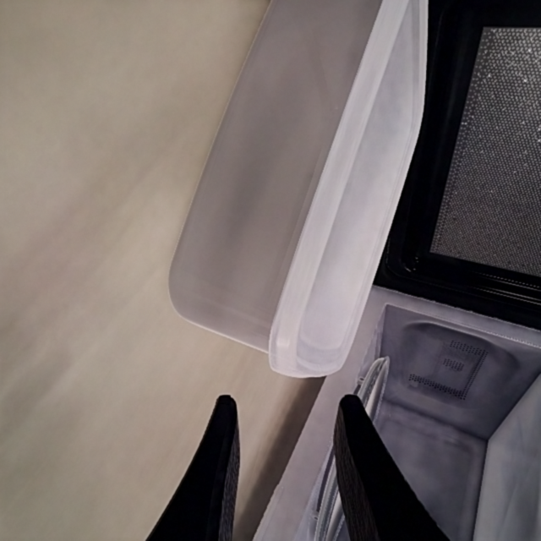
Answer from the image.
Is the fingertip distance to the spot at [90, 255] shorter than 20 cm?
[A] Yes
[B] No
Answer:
A
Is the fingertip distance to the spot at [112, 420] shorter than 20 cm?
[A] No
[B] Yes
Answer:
B
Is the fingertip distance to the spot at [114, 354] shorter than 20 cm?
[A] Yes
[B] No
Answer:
A
